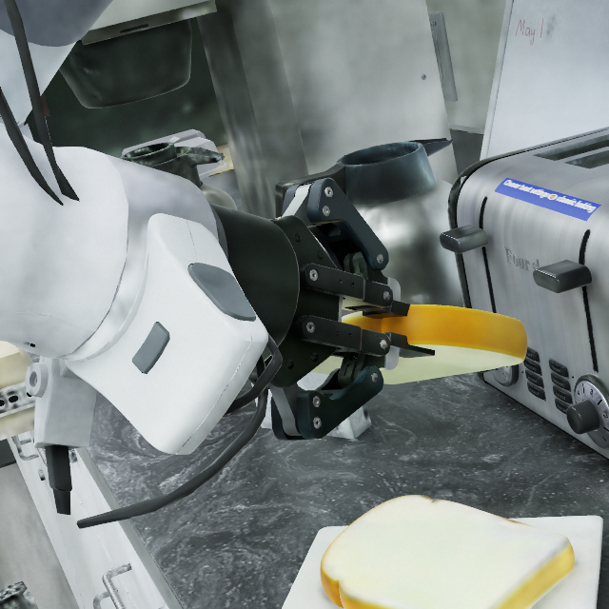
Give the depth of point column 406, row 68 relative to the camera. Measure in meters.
1.283 m
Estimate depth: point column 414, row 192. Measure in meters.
1.127 m
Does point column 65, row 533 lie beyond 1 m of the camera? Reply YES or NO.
YES
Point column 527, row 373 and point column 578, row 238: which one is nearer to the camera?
point column 578, row 238
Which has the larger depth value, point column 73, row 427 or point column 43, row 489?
point column 43, row 489
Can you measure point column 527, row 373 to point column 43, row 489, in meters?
1.489 m
